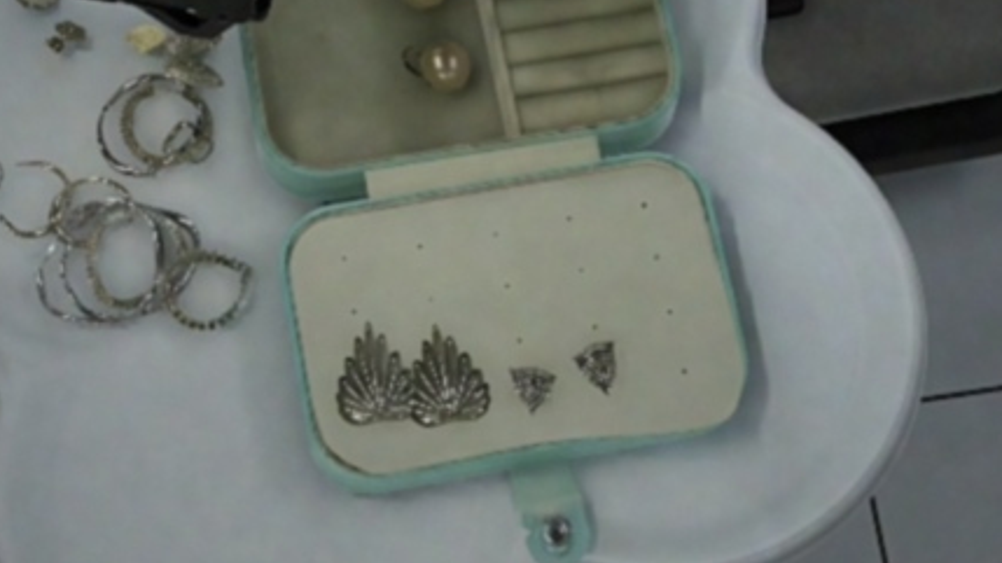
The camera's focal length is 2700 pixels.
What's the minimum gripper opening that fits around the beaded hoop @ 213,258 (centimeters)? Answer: 3
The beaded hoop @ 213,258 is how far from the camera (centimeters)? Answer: 99
